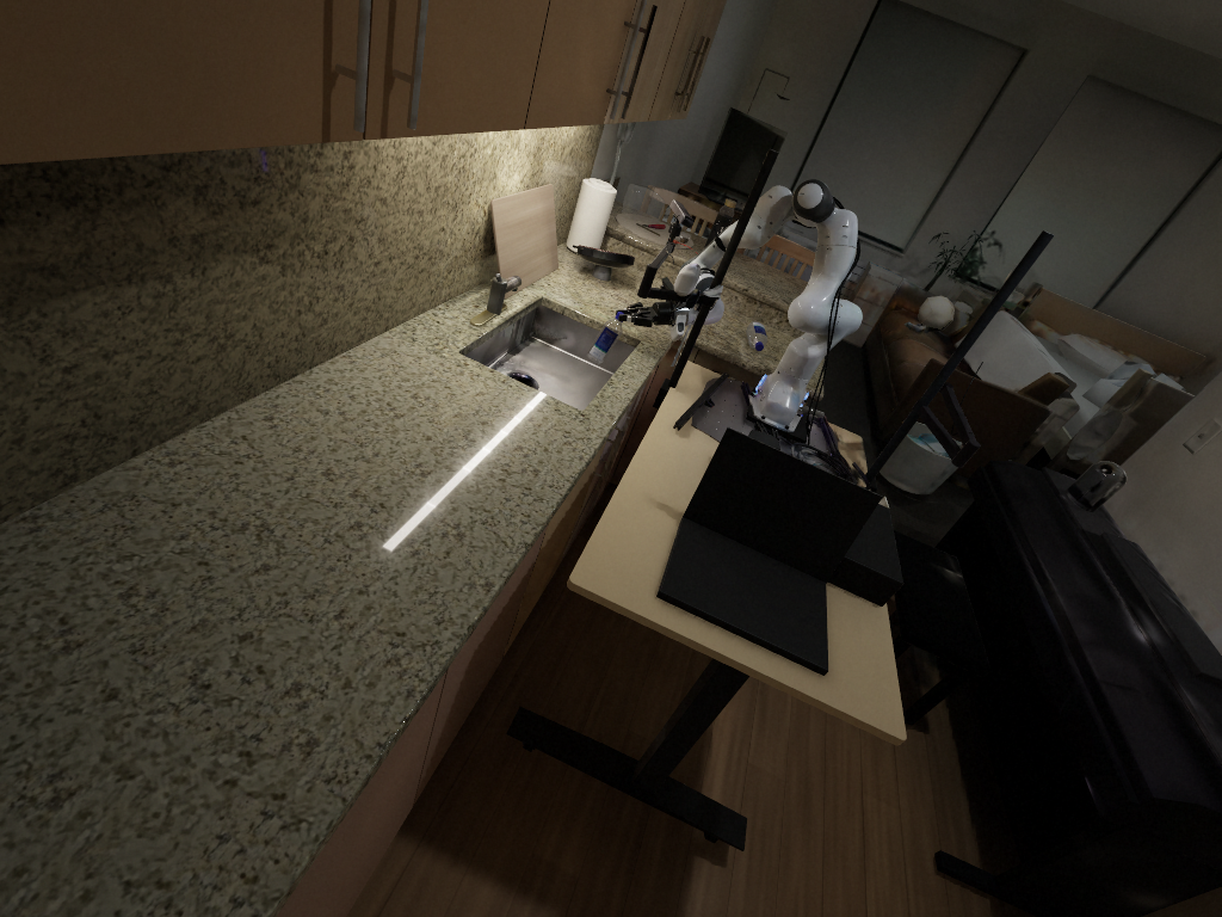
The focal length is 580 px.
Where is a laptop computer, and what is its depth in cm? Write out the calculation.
Position in the image: (755, 553)
Edges: (736, 635), (812, 465)
Size in pixels = sqrt((812 - 736)^2 + (635 - 465)^2) = 186 px
True size: about 39.8 cm
Distance = focal length * true size / size in pixels = 580 * 39.8 / 186 = 124.1 cm
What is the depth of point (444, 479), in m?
1.17
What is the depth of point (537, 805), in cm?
155.3
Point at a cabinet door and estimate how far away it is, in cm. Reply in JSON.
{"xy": [679, 49], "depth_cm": 176.2}
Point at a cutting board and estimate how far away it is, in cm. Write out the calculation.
Position in the image: (528, 211)
Edges: (521, 192), (531, 284)
Size in pixels = sqrt((531 - 521)^2 + (284 - 192)^2) = 93 px
True size: about 29.6 cm
Distance = focal length * true size / size in pixels = 580 * 29.6 / 93 = 184.6 cm
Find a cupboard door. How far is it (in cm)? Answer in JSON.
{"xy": [579, 69], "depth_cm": 118.3}
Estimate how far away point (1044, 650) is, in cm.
177.5
